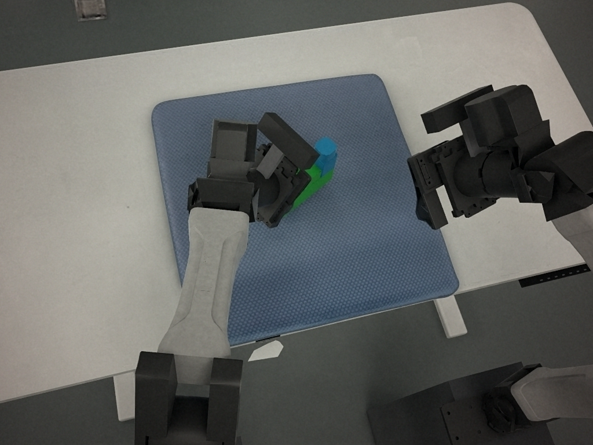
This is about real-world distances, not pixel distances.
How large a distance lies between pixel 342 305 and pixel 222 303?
0.378m

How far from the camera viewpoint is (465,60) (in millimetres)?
1116

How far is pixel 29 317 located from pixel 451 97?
2.818 ft

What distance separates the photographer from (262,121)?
2.382ft

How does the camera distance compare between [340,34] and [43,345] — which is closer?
[43,345]

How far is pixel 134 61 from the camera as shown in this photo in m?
1.041

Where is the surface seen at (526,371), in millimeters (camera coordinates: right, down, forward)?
(347, 225, 814)

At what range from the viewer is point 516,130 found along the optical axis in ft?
1.816

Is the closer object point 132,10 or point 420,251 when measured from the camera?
point 420,251

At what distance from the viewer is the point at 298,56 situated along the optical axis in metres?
1.081

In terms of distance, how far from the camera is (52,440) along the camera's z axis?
1.442 meters

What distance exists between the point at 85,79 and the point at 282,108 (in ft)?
1.230

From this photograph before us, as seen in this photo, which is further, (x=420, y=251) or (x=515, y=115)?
(x=420, y=251)

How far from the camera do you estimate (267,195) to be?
740 millimetres

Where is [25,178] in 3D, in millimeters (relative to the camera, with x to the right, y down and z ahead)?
(-465, -75, 924)

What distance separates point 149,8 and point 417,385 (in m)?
1.655

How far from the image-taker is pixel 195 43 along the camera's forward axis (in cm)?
200.9

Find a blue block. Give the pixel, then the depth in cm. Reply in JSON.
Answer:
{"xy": [326, 146], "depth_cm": 84.0}
